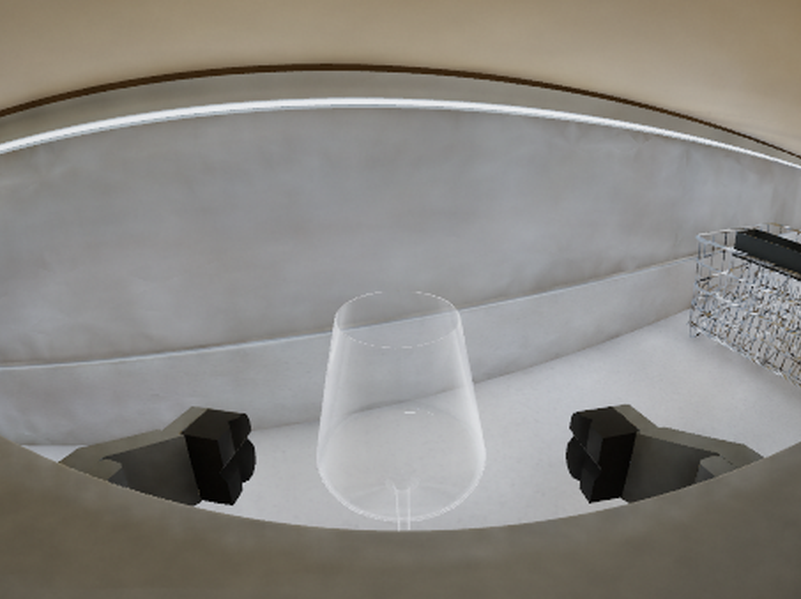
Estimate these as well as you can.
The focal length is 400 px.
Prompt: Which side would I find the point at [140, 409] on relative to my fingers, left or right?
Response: Left.

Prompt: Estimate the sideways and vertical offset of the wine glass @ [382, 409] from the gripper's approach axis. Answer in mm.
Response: Left by 10 mm, down by 12 mm.

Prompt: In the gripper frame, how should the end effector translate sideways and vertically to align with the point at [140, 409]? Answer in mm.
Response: Left by 269 mm, down by 117 mm.

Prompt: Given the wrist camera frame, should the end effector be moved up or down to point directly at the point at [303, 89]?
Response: Up.

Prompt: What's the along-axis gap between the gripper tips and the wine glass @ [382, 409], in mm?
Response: 45 mm.

